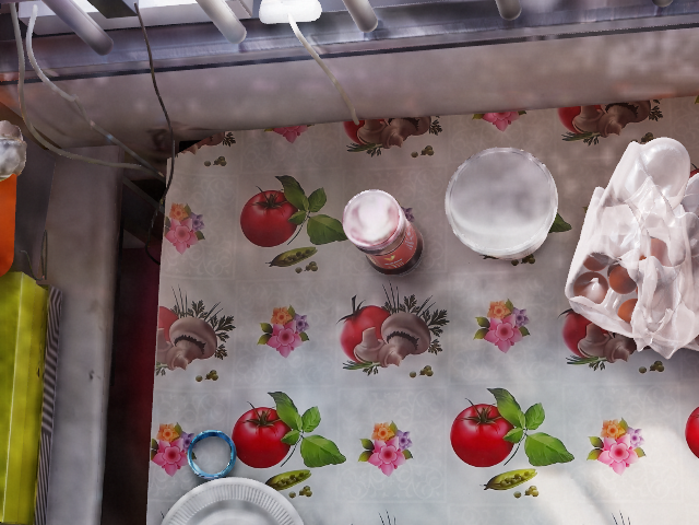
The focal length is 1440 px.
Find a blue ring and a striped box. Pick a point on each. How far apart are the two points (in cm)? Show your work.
Blue ring: pixel (225, 470), depth ≈ 162.7 cm
Striped box: pixel (48, 384), depth ≈ 169.6 cm
Offset across the image ≈ 23.3 cm
Depth offset = 169.6 - 162.7 = 6.9 cm
Straight-line distance = sqrt(offset across the image^2 + depth offset^2) = sqrt(23.3^2 + 6.9^2) = 24.3 cm
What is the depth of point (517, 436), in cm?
157.1
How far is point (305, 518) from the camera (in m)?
1.604
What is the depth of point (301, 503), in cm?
160.9
